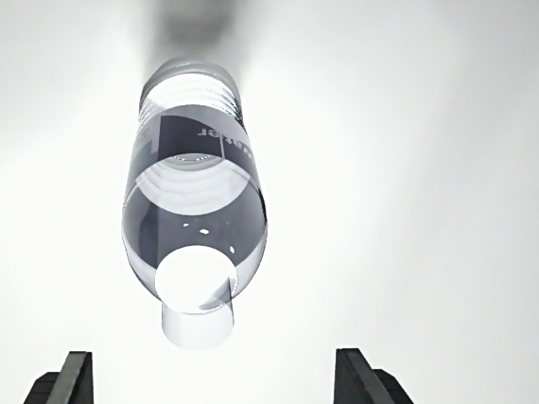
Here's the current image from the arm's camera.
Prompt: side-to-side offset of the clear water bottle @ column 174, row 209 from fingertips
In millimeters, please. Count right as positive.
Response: -12

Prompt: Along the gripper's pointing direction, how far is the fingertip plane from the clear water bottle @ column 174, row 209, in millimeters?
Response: 71

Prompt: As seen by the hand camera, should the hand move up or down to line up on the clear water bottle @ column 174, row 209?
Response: up

